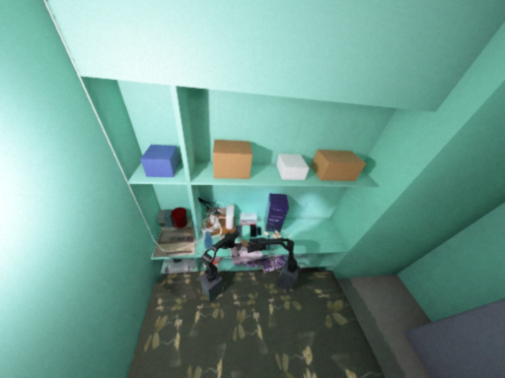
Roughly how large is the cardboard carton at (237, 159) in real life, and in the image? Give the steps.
Actual size ≈ 27.6 cm
Endpoints: (213, 159), (251, 159)
Size in pixels = 251 − 213 = 38 px
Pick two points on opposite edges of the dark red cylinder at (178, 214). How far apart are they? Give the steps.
Actual size ≈ 21.8 cm
Endpoints: (177, 207), (182, 228)
Size in pixels = √((182 − 177)² + (228 − 207)²) = 22 px
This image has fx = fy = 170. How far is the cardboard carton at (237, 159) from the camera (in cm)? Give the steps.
Distance = focal length × actual size ÷ size in pixels = 170 × 27.6 ÷ 38 = 123.5 cm
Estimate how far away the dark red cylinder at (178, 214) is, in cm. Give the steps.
Distance = focal length × actual size ÷ size in pixels = 170 × 21.8 ÷ 22 = 168.5 cm
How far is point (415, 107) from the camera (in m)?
1.07
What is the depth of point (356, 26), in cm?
78.5
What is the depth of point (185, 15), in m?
0.70
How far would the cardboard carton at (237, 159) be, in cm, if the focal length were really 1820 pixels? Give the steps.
Distance = focal length × actual size ÷ size in pixels = 1820 × 27.6 ÷ 38 = 1321.9 cm
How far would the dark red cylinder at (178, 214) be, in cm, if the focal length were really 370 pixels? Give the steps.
Distance = focal length × actual size ÷ size in pixels = 370 × 21.8 ÷ 22 = 366.6 cm
